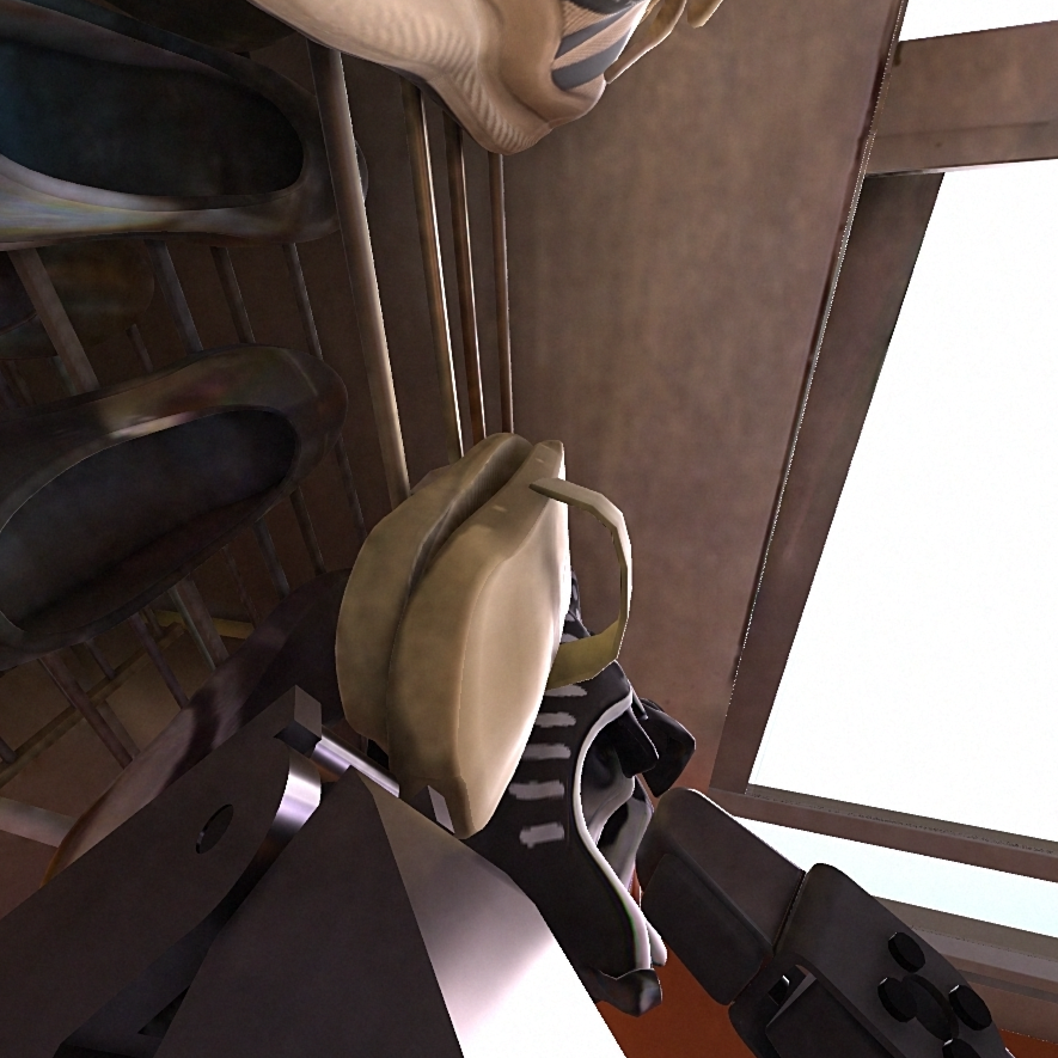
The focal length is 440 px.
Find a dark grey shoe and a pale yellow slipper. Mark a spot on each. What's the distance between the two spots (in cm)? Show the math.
Dark grey shoe: at (159, 484), depth: about 21.7 cm
Pale yellow slipper: at (457, 699), depth: about 9.4 cm
Gap across the image: about 16.9 cm
Depth gap = 21.7 - 9.4 = 12.3 cm
Distance = sqrt(gap across the image^2 + depth gap^2) = sqrt(16.9^2 + 12.3^2) = 20.9 cm
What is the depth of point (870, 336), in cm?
33.0
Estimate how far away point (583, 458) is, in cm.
38.0
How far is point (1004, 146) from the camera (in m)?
0.256
